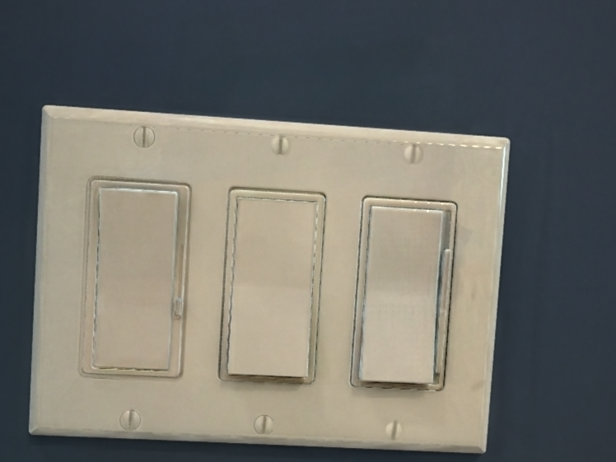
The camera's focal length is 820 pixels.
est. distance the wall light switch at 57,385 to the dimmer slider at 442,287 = 13.7 centimeters
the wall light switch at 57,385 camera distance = 28.2 centimeters
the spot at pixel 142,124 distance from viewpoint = 27.9 centimeters
